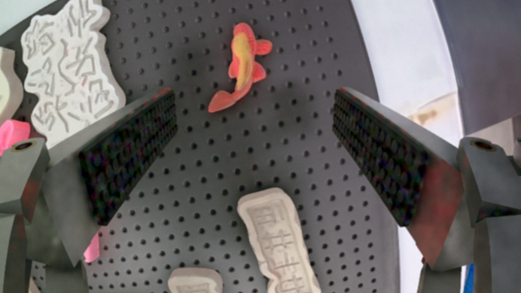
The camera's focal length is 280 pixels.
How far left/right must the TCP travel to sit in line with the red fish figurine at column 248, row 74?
Left 0.5 centimetres
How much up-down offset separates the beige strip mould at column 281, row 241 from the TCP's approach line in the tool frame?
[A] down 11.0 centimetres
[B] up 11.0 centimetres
A
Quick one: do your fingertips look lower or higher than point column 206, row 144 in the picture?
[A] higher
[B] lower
A
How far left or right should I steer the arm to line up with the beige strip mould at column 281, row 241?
Right 2.0 centimetres
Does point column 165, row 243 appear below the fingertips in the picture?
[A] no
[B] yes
B
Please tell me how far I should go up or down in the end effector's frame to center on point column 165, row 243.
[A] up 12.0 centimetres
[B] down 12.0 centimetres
B
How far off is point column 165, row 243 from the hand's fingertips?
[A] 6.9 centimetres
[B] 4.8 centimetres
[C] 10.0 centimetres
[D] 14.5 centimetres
D
